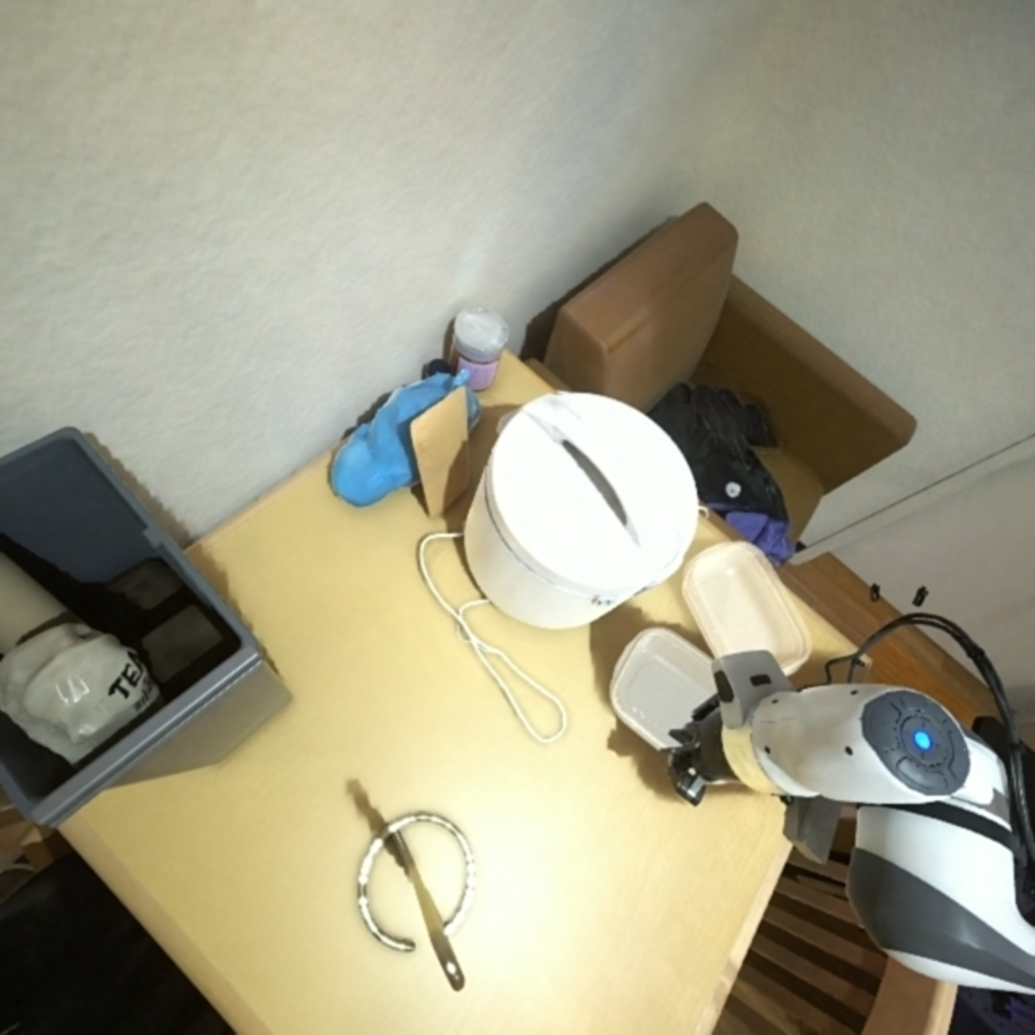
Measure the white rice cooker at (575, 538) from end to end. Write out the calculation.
Real span ≈ 31.1 cm
Endpoints: (546, 627), (621, 402)
Span in the image = √((621 − 546)² + (627 − 402)²) = 237 px
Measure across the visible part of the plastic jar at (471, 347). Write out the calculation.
Real span ≈ 8.1 cm
Endpoints: (452, 341), (501, 357)
Span in the image = √((501 − 452)² + (357 − 341)²) = 52 px
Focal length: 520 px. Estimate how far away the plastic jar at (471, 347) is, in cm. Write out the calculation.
Distance = focal length × real span / span in the image = 520 × 8.1 / 52 = 81.0 cm
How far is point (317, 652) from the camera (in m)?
0.694
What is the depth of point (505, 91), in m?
0.596
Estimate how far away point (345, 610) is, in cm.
72.4
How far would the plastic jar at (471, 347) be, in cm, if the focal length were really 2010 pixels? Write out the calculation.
Distance = focal length × real span / span in the image = 2010 × 8.1 / 52 = 313.1 cm
